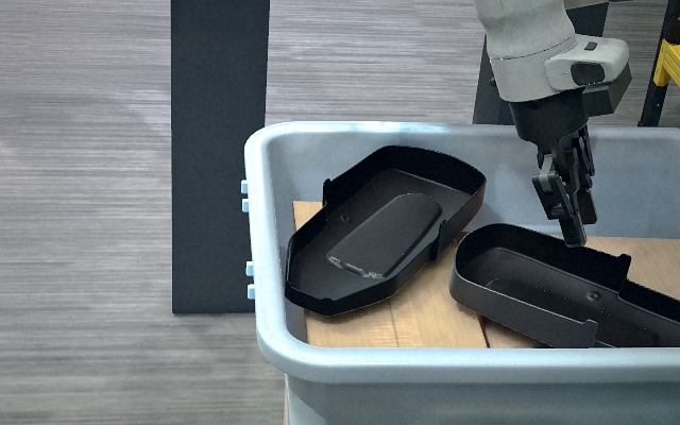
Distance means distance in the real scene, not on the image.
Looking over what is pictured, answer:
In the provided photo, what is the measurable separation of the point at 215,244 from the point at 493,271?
2.306 ft

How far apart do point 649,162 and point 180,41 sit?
678 mm

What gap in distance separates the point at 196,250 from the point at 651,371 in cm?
95.8

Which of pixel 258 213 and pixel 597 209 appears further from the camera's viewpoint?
pixel 597 209

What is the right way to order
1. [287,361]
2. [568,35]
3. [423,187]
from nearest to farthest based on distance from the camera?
[287,361]
[568,35]
[423,187]

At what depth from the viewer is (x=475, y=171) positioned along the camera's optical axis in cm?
131.6

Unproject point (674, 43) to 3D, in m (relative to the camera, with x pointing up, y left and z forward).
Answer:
(0.365, -0.721, 2.465)

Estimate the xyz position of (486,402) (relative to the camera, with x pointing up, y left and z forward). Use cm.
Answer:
(-17.6, -13.5, 105.9)

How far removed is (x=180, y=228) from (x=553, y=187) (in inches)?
32.04

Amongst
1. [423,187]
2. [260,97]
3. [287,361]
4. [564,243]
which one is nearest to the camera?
[287,361]

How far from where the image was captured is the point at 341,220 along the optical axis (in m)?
1.268

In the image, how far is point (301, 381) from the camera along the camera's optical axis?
103.8 cm

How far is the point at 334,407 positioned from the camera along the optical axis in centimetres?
104.5

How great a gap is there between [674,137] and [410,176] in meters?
0.329

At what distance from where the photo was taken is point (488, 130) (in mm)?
1372

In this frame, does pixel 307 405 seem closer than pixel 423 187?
Yes

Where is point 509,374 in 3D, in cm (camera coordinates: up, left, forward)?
(-14.2, -14.9, 100.4)

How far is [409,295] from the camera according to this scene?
3.853 ft

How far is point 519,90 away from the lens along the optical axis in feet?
3.695

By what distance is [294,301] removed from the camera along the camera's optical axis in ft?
3.681

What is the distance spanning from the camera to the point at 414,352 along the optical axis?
3.286 ft

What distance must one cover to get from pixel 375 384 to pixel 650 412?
0.894 ft
